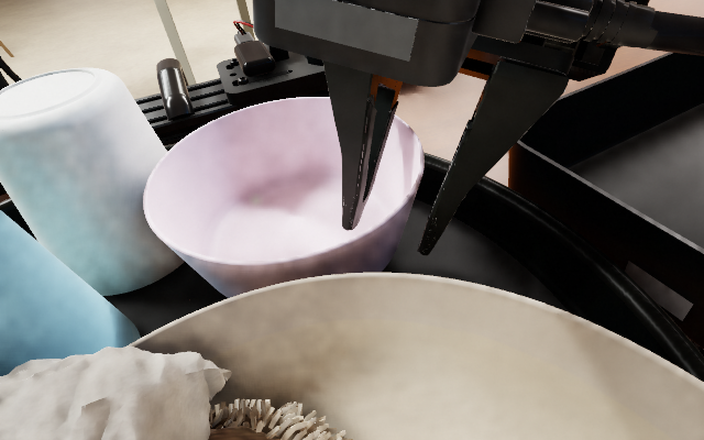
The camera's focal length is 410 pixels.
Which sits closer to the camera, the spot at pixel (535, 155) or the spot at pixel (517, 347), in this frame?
spot at pixel (517, 347)
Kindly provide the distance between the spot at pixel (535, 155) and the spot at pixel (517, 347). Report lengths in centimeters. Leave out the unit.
9.3
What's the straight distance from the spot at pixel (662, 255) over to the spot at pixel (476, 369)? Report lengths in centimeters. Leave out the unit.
8.1
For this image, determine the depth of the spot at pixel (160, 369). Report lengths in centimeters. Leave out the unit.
10.5
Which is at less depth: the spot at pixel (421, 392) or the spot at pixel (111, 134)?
spot at pixel (421, 392)
